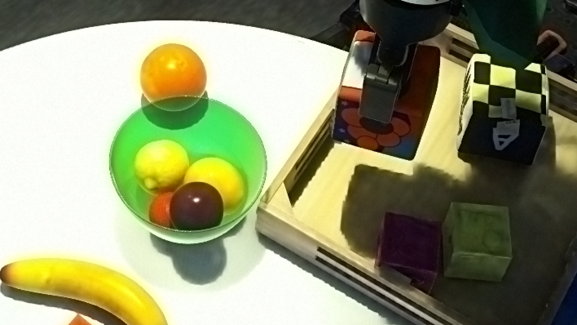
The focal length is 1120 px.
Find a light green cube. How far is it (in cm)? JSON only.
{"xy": [476, 251], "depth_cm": 104.1}
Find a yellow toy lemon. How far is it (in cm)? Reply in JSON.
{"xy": [159, 166], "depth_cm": 109.8}
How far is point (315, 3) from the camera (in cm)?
262.2
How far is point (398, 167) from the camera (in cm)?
115.5
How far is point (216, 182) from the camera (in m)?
1.087
